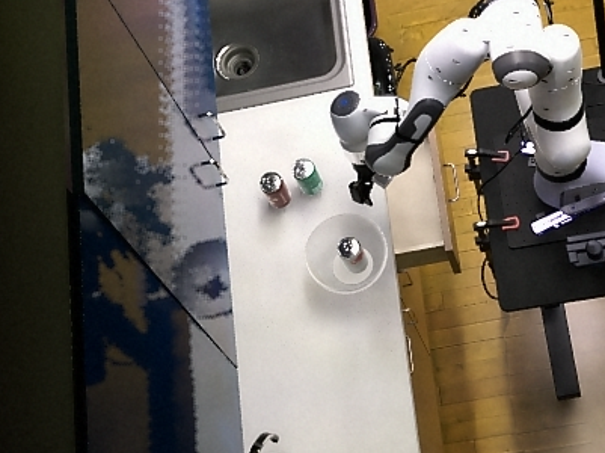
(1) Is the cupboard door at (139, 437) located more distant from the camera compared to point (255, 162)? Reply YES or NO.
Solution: NO
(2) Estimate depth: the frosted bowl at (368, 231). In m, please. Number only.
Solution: 3.53
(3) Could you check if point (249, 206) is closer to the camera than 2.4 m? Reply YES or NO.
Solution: NO
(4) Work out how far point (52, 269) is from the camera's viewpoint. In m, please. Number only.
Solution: 2.03
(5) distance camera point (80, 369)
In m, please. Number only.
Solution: 2.04
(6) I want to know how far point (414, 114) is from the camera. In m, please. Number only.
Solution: 3.01
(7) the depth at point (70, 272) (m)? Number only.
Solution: 2.10
